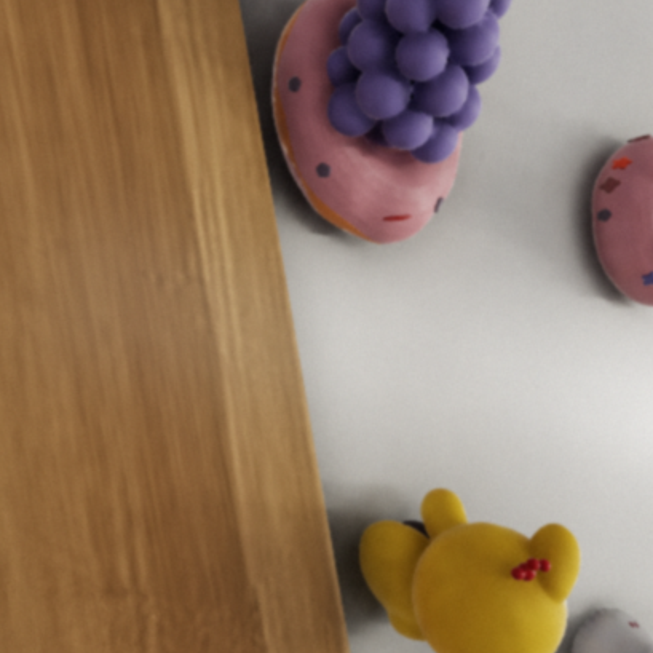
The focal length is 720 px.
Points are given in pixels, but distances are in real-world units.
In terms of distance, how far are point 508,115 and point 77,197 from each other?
0.485ft

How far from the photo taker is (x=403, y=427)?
0.677ft

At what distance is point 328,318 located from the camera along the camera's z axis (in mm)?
193

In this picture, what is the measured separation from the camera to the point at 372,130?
175 mm

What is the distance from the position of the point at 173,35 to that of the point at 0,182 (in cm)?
4.9

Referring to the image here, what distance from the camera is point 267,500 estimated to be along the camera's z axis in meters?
0.164

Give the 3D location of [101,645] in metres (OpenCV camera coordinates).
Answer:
(-0.044, 0.062, 0.144)

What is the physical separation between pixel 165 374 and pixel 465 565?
0.077m

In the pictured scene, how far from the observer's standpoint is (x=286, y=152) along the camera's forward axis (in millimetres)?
177

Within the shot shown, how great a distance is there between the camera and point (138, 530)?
0.486ft

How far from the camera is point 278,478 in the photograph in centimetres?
16.6

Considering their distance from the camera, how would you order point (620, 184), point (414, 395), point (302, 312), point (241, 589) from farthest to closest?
1. point (620, 184)
2. point (414, 395)
3. point (302, 312)
4. point (241, 589)

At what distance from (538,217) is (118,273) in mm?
148

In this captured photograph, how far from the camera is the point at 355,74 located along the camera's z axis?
16.6cm

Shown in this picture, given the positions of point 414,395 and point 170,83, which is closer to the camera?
point 170,83

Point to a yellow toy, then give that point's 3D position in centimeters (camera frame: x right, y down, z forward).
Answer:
(463, 573), at (3.0, 5.3, 15.9)

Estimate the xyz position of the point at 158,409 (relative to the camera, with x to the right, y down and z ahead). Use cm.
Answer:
(-3.5, 1.7, 15.0)

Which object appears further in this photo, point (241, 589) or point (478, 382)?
point (478, 382)
